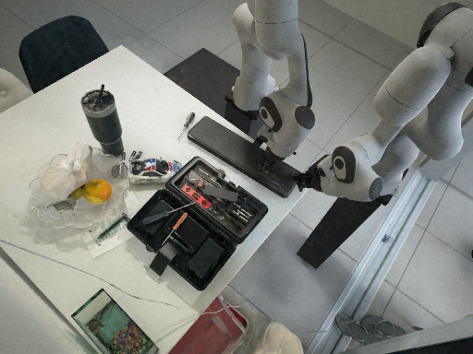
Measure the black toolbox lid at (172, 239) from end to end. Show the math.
Real span ≈ 32.1 cm
Opposite edges: (137, 211), (217, 274)
Span in pixels = √((217 - 137)² + (274 - 211)²) = 102 px
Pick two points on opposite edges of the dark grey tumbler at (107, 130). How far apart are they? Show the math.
Real span ≈ 9.4 cm
Opposite edges: (93, 134), (121, 127)
Span in pixels = √((121 - 93)² + (134 - 127)²) = 29 px
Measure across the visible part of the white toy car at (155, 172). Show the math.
Real span ≈ 8.4 cm
Opposite edges: (155, 158), (155, 182)
Span in pixels = 182 - 158 = 24 px
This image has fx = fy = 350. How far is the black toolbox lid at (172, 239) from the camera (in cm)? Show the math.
Depth = focal length · real span / span in pixels = 350 · 32.1 / 102 = 110.1 cm
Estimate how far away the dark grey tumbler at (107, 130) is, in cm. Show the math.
Depth = focal length · real span / span in pixels = 350 · 9.4 / 29 = 113.4 cm
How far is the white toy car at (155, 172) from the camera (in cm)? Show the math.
Depth = focal length · real span / span in pixels = 350 · 8.4 / 24 = 122.5 cm
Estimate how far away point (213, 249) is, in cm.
105.7
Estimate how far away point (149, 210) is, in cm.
113.5
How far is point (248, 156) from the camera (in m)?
1.319
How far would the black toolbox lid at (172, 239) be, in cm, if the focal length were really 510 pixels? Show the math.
Depth = focal length · real span / span in pixels = 510 · 32.1 / 102 = 160.5 cm
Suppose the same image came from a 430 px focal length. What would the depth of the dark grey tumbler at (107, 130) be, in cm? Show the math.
Depth = focal length · real span / span in pixels = 430 · 9.4 / 29 = 139.4 cm
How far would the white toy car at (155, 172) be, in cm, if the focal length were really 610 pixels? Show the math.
Depth = focal length · real span / span in pixels = 610 · 8.4 / 24 = 213.5 cm
